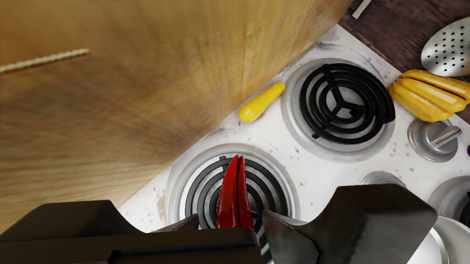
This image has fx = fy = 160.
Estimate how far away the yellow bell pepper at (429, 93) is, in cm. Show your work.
True size ≈ 5.1 cm
Opposite edges: (422, 120), (435, 74)
Size in pixels = √((435 - 422)² + (120 - 74)²) = 48 px
Distance = focal length · true size / size in pixels = 160 · 5.1 / 48 = 17.0 cm
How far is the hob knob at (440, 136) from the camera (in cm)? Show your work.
True size ≈ 3.7 cm
Opposite edges: (437, 153), (443, 123)
Size in pixels = √((443 - 437)² + (153 - 123)²) = 31 px
Distance = focal length · true size / size in pixels = 160 · 3.7 / 31 = 19.1 cm
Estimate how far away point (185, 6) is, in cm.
6.0
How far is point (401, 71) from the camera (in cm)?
22.1
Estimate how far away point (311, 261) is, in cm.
6.5
